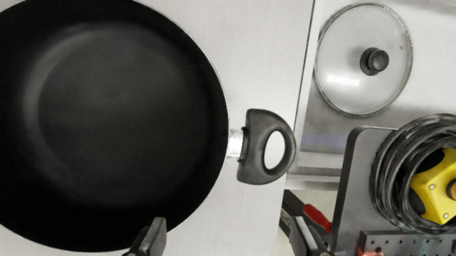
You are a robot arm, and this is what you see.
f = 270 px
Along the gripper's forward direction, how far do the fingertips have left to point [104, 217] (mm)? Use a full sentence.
The forward distance from the fingertips along the tool axis to point [104, 217] is 117 mm.

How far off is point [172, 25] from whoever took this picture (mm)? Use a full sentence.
The photo places point [172, 25] at a depth of 256 mm.

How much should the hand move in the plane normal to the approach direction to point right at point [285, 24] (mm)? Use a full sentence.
In gripper coordinates, pointing the fingers straight at point [285, 24] calls for a shift of 79 mm right and 170 mm up.

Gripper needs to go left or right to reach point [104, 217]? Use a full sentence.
Measured against the claw, point [104, 217] lies left.

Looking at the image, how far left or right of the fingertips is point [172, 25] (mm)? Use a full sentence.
Relative to the jaws, the side-to-side position of point [172, 25] is 53 mm left.

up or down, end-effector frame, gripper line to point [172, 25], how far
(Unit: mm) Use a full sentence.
Seen from the wrist camera, point [172, 25] sits off the gripper axis vertically, at 149 mm up.

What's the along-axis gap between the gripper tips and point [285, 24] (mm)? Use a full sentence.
The approach-axis offset between the TCP and point [285, 24] is 207 mm.

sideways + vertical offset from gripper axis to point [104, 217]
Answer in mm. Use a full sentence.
In the end effector's frame, pointing the fingers straight at point [104, 217] calls for a shift of 150 mm left and 67 mm down.

